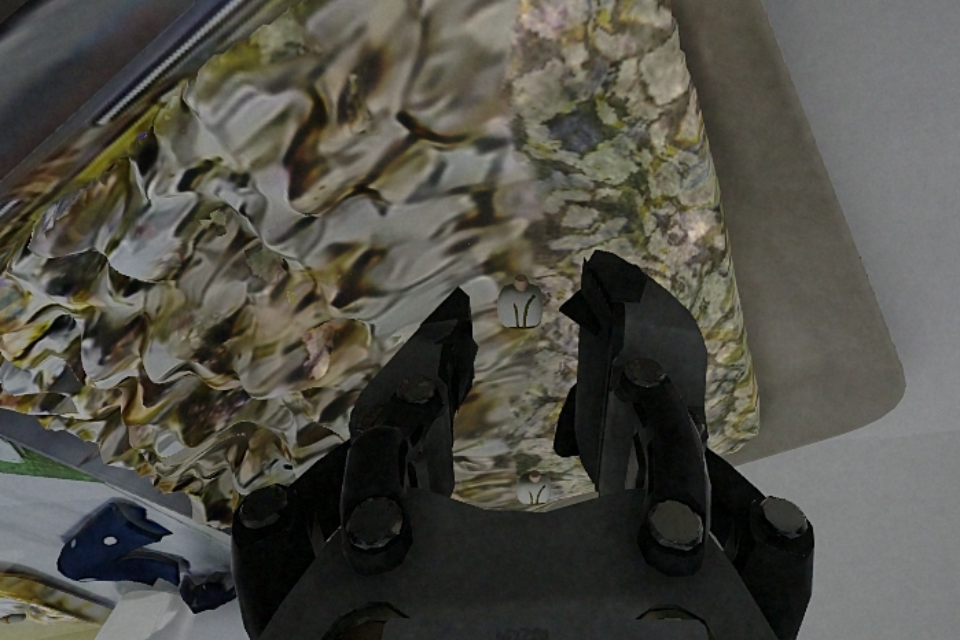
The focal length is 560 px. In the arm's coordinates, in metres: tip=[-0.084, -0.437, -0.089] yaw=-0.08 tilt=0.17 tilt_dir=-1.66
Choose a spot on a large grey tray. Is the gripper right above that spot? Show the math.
Large grey tray: pixel (775, 234)
Where the gripper would land: (522, 304)
Offset right in the picture ≈ 0.079 m
Offset up in the picture ≈ 0.011 m
Picture right, in the arm's axes = (cos(yaw), sin(yaw)) = (cos(-0.08), sin(-0.08)) = (0.997, -0.080)
Picture up, in the arm's axes = (-sin(yaw), cos(yaw)) = (0.080, 0.997)
Move = offset right × picture right + offset up × picture up = 0.079 × (0.997, -0.080) + 0.011 × (0.080, 0.997) = (0.080, 0.005) m
New position = tip + move = (-0.084, -0.437) + (0.080, 0.005) = (-0.004, -0.432) m
Distance to move = √(0.080² + 0.005²) = 0.080 m
Lined up (within 0.02 m)? 0.080 ≥ 0.02, so no
